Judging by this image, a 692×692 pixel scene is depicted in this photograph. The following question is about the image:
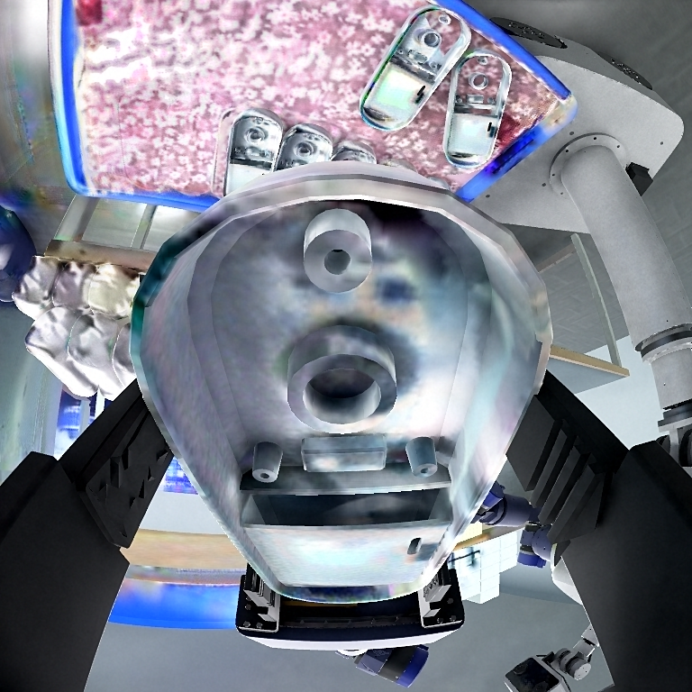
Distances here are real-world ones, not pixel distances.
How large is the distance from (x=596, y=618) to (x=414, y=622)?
0.19 metres

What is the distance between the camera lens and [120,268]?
0.39 meters

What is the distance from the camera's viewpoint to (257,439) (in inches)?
3.43

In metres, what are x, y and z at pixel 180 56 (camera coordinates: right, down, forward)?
(-0.186, -0.326, 0.253)

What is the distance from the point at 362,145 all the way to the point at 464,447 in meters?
0.43

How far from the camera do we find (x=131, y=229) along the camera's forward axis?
1290mm

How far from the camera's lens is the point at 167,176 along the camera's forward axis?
16.81 inches

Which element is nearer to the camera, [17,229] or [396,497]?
[396,497]

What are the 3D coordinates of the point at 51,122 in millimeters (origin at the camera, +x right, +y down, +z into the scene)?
(-1017, -771, 680)

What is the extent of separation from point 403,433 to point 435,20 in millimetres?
395

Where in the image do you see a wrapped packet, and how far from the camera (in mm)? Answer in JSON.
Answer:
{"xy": [52, 336], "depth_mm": 325}

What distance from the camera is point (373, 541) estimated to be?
90 millimetres

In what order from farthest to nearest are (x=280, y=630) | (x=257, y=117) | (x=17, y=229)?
(x=17, y=229), (x=257, y=117), (x=280, y=630)

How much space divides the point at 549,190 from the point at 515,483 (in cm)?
114.9

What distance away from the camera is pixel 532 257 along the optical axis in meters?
1.58

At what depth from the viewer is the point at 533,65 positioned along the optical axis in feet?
0.82

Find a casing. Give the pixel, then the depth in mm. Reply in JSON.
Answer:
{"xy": [345, 326], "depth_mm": 67}

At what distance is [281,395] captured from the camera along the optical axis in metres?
0.08

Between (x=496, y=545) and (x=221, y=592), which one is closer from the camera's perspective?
(x=221, y=592)
